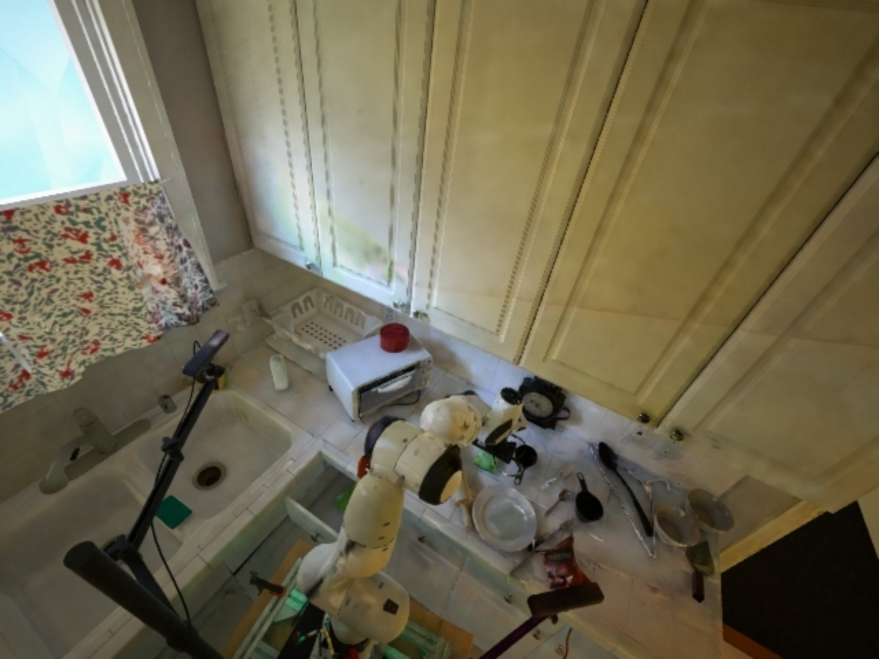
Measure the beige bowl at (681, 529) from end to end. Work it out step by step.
True size ≈ 13.4 cm
Endpoints: (677, 506), (677, 546)
Apparent size = 546 − 506 = 40 px
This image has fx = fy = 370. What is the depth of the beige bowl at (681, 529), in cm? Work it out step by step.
Distance = focal length × true size ÷ apparent size = 370 × 13.4 ÷ 40 = 124.0 cm
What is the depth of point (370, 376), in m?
1.359
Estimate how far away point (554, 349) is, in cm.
99.1
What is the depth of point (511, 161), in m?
0.796
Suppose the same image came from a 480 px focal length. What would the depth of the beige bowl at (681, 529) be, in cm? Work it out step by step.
Distance = focal length × true size ÷ apparent size = 480 × 13.4 ÷ 40 = 160.8 cm
